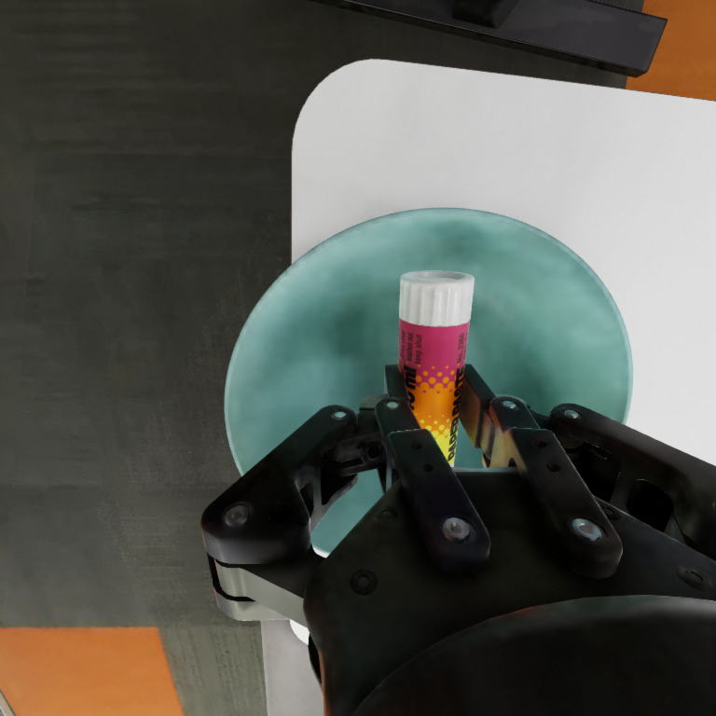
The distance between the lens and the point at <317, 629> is 6 centimetres.
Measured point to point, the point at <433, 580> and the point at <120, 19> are 99 centimetres apart.
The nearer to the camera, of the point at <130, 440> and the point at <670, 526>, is the point at <670, 526>.
